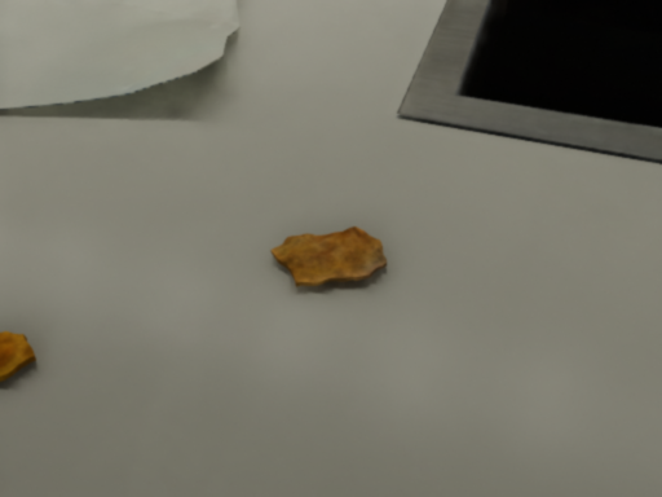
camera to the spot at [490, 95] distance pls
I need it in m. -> 0.758
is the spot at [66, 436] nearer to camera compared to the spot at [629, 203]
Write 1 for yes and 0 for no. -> 1
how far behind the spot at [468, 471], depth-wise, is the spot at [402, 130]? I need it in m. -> 0.082
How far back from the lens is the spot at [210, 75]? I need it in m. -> 0.257
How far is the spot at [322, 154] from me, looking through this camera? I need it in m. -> 0.224
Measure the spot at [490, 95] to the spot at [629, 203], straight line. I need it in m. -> 0.582
